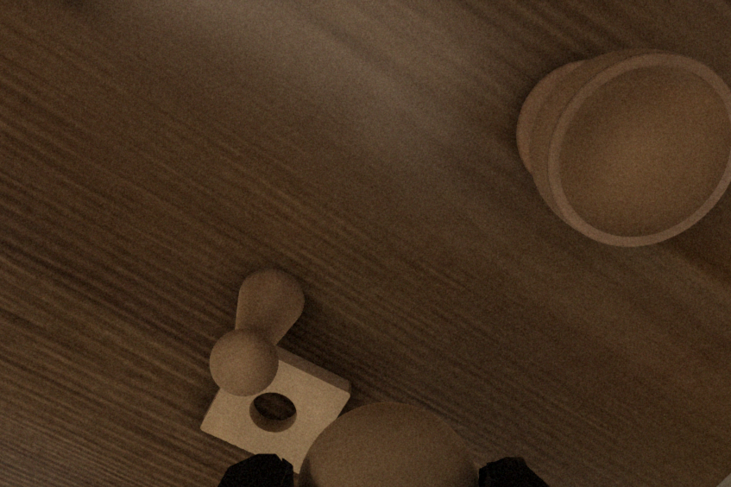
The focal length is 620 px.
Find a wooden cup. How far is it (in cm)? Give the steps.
Position in the image: (678, 130)
Edges: (608, 52), (658, 242)
Span in pixels = √((658 - 608)² + (242 - 52)²) = 196 px
Physical span ≈ 4.9 cm
Distance = focal length · physical span / span in pixels = 620 · 4.9 / 196 = 15.5 cm
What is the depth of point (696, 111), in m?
0.16
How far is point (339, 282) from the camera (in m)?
0.23
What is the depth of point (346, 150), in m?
0.21
